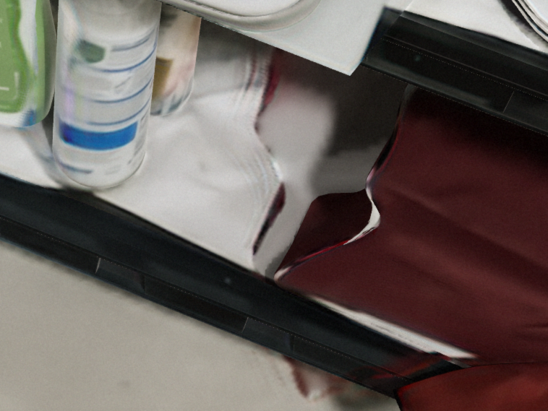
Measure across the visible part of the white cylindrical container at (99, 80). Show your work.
Physical size ≈ 5.9 cm
Edge pixels: (55, 75), (152, 86)
Size in pixels = √((152 - 55)² + (86 - 75)²) = 98 px
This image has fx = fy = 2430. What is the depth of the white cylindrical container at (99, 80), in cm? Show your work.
Distance from the camera = focal length × physical size / size in pixels = 2430 × 5.9 / 98 = 146.3 cm
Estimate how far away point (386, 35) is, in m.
1.232
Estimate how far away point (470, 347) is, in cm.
147.0
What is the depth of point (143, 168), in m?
1.559
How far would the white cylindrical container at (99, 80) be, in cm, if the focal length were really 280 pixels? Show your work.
Distance from the camera = focal length × physical size / size in pixels = 280 × 5.9 / 98 = 16.9 cm
